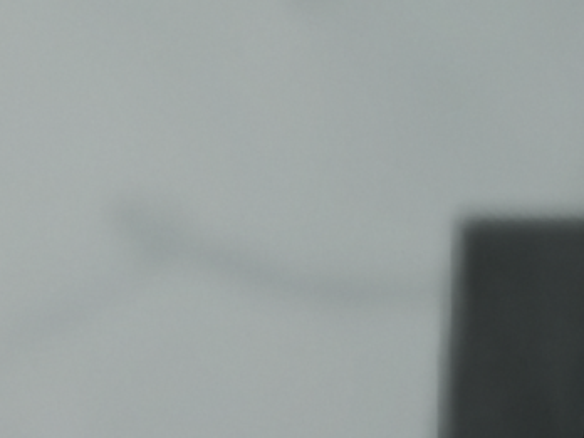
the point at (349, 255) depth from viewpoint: 0.12 meters
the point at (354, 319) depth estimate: 0.12 meters
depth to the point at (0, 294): 0.12 meters
